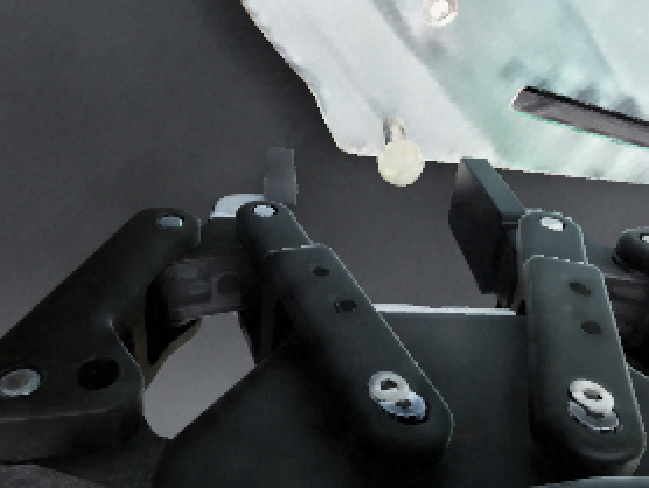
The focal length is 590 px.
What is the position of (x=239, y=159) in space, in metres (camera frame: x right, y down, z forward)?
(-0.036, -0.035, 0.235)

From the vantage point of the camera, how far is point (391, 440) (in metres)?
0.071

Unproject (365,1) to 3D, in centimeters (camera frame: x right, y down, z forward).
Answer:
(1.1, -7.3, 17.4)

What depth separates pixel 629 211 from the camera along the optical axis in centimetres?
25.7

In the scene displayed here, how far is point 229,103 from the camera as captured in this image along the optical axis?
0.219m

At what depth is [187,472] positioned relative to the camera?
0.070 m

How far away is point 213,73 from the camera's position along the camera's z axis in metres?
0.211

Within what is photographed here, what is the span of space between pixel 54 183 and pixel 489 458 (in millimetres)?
218

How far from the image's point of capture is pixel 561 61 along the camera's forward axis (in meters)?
0.189

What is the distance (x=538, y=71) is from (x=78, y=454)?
0.172 metres

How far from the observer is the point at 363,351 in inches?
3.22

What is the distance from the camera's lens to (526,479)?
2.94 inches

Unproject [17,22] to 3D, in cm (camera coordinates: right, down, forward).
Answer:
(-10.9, -7.9, 19.5)

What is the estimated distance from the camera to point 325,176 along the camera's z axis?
0.793 ft
